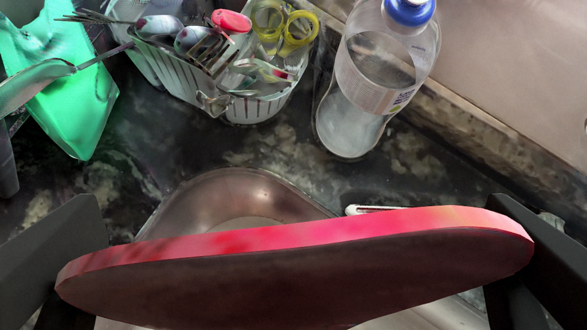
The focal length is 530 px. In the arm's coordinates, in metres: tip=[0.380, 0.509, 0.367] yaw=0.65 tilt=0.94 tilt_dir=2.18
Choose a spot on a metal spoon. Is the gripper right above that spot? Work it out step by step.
Metal spoon: pixel (35, 82)
Spot straight below the gripper: (266, 287)
Error right in the picture: about -0.154 m
Error up in the picture: about 0.123 m
Picture right, in the arm's axes = (cos(yaw), sin(yaw)) = (cos(0.65), sin(0.65)) = (0.796, 0.605)
Picture up, in the arm's axes = (-sin(yaw), cos(yaw)) = (-0.605, 0.796)
Move = error right * picture right + error up * picture up = -0.154 * (0.796, 0.605) + 0.123 * (-0.605, 0.796) = (-0.197, 0.005) m
Target = tip + move = (0.380, 0.509) + (-0.197, 0.005) = (0.183, 0.514) m
Distance to move = sqrt((-0.197)^2 + 0.005^2) = 0.197 m
Lined up (within 0.02 m)? 0.197 >= 0.02, so no
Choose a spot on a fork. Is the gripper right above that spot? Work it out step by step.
Fork: pixel (89, 18)
Spot straight below the gripper: (266, 287)
Error right in the picture: about -0.115 m
Error up in the picture: about 0.156 m
Picture right, in the arm's axes = (cos(yaw), sin(yaw)) = (cos(0.65), sin(0.65)) = (0.796, 0.605)
Picture up, in the arm's axes = (-sin(yaw), cos(yaw)) = (-0.605, 0.796)
Move = error right * picture right + error up * picture up = -0.115 * (0.796, 0.605) + 0.156 * (-0.605, 0.796) = (-0.186, 0.055) m
Target = tip + move = (0.380, 0.509) + (-0.186, 0.055) = (0.194, 0.564) m
Distance to move = sqrt((-0.186)^2 + 0.055^2) = 0.194 m
Lined up (within 0.02 m)? 0.194 >= 0.02, so no
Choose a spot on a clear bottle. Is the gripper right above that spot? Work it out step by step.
Clear bottle: pixel (363, 110)
Spot straight below the gripper: (266, 287)
Error right in the picture: about 0.063 m
Error up in the picture: about 0.113 m
Picture right, in the arm's axes = (cos(yaw), sin(yaw)) = (cos(0.65), sin(0.65)) = (0.796, 0.605)
Picture up, in the arm's axes = (-sin(yaw), cos(yaw)) = (-0.605, 0.796)
Move = error right * picture right + error up * picture up = 0.063 * (0.796, 0.605) + 0.113 * (-0.605, 0.796) = (-0.018, 0.128) m
Target = tip + move = (0.380, 0.509) + (-0.018, 0.128) = (0.362, 0.637) m
Distance to move = sqrt((-0.018)^2 + 0.128^2) = 0.129 m
Lined up (within 0.02 m)? 0.129 >= 0.02, so no
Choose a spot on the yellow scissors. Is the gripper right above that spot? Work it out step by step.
Yellow scissors: pixel (267, 39)
Spot straight below the gripper: (266, 287)
Error right in the picture: about -0.003 m
Error up in the picture: about 0.188 m
Picture right, in the arm's axes = (cos(yaw), sin(yaw)) = (cos(0.65), sin(0.65)) = (0.796, 0.605)
Picture up, in the arm's axes = (-sin(yaw), cos(yaw)) = (-0.605, 0.796)
Move = error right * picture right + error up * picture up = -0.003 * (0.796, 0.605) + 0.188 * (-0.605, 0.796) = (-0.116, 0.148) m
Target = tip + move = (0.380, 0.509) + (-0.116, 0.148) = (0.264, 0.657) m
Distance to move = sqrt((-0.116)^2 + 0.148^2) = 0.188 m
Lined up (within 0.02 m)? 0.188 >= 0.02, so no
